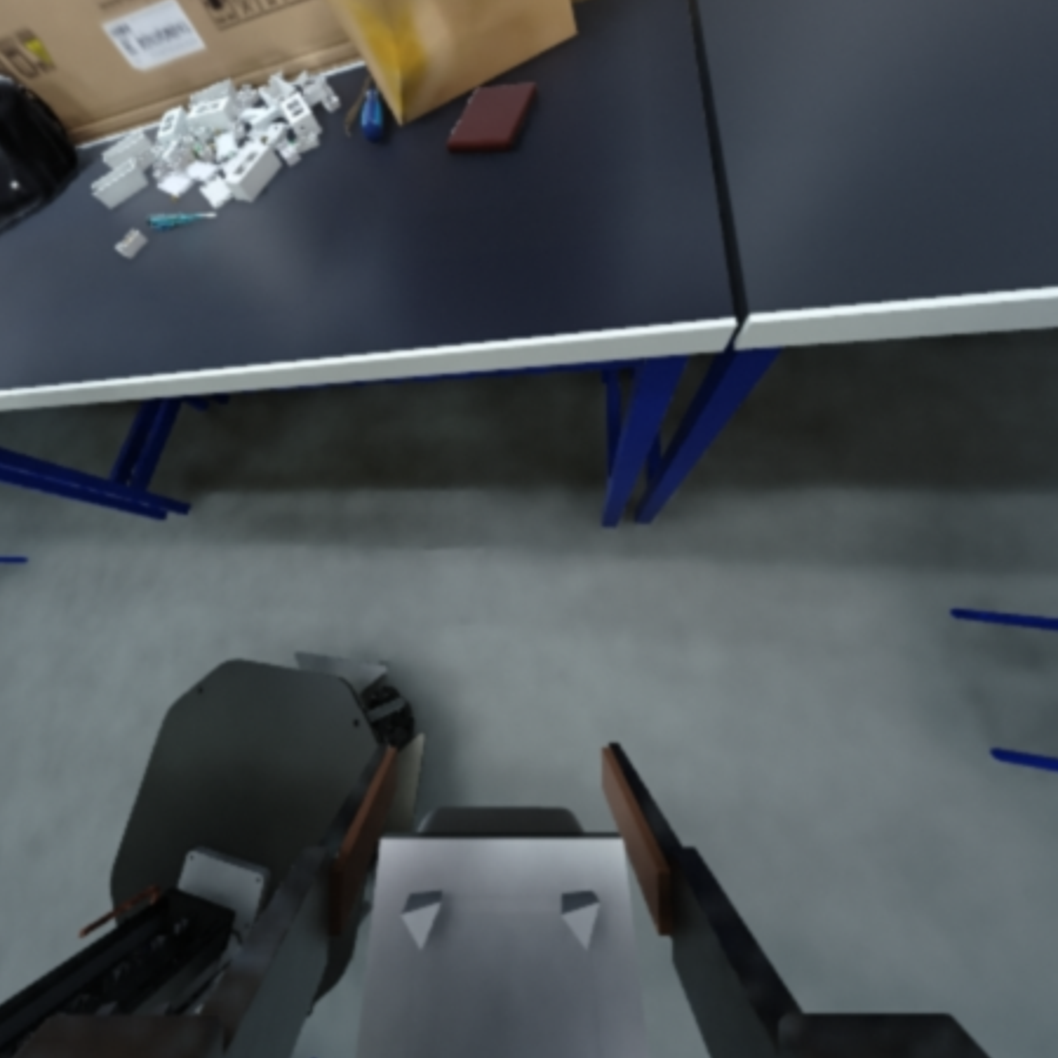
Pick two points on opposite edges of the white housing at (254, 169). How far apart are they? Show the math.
True size ~ 8.5 cm
Endpoints: (233, 195), (272, 149)
Size in the image = sqrt((272 - 233)**2 + (195 - 149)**2) = 60 px
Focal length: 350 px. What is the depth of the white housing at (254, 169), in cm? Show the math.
Depth = focal length * true size / size in the image = 350 * 8.5 / 60 = 49.6 cm
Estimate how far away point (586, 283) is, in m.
0.338
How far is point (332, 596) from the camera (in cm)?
110.9
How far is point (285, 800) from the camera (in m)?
0.655
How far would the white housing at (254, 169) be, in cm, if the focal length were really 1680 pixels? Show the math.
Depth = focal length * true size / size in the image = 1680 * 8.5 / 60 = 238.0 cm
